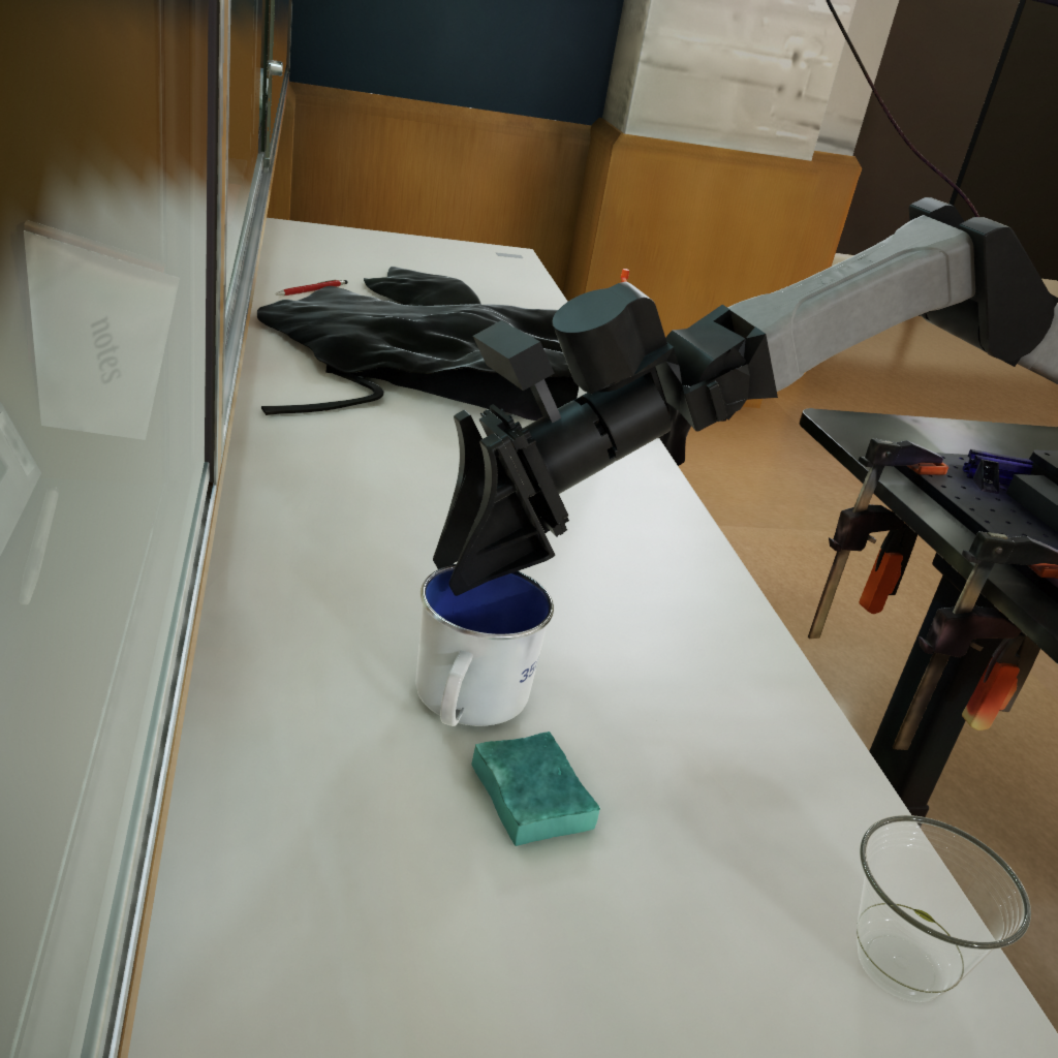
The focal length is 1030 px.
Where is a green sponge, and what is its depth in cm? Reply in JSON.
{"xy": [531, 780], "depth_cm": 69.0}
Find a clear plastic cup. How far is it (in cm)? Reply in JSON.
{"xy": [924, 895], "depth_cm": 64.3}
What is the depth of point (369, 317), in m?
1.408
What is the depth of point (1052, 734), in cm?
221.3
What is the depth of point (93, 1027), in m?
0.384
